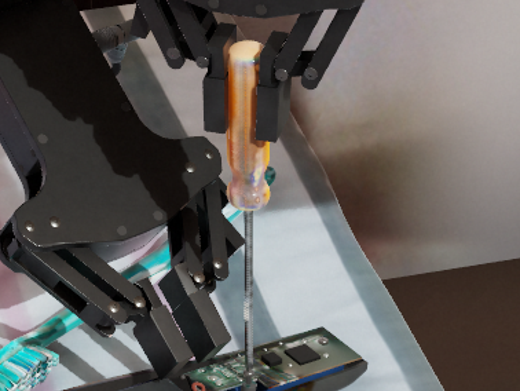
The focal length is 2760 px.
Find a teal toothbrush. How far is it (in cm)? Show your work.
Pixel: (13, 372)
Opposite edges: (16, 338), (46, 378)
Size in the image = √((46 − 16)² + (378 − 338)²) = 50 px
Actual size ≈ 1.9 cm
Distance from the camera = focal length × actual size ÷ size in the image = 2760 × 1.9 ÷ 50 = 104.9 cm
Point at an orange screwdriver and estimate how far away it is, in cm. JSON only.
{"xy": [245, 171], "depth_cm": 94.3}
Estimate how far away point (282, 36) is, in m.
0.923
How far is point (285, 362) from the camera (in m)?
1.017
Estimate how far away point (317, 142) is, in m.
2.189
